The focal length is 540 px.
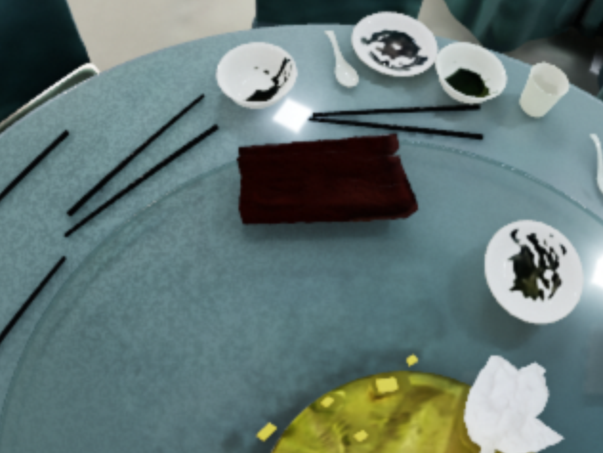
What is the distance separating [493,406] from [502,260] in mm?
192

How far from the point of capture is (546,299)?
644 mm

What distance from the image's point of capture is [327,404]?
586 millimetres

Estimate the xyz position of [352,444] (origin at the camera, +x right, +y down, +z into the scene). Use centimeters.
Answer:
(5.1, 24.6, 57.4)

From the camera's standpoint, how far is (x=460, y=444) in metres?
0.57

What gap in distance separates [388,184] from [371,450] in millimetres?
331

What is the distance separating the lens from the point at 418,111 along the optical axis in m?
0.79

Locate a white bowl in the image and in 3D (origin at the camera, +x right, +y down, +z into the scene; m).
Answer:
(254,86), at (-0.073, -0.208, 0.793)

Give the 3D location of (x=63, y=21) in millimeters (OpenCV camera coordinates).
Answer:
(-530, -424, 1039)

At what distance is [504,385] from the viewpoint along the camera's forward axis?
1.918ft

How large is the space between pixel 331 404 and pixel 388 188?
277mm

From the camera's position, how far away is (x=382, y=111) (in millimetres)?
784

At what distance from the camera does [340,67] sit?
81.7cm

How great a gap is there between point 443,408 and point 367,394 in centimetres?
9.1

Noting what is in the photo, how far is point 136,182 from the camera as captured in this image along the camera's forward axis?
2.357 ft
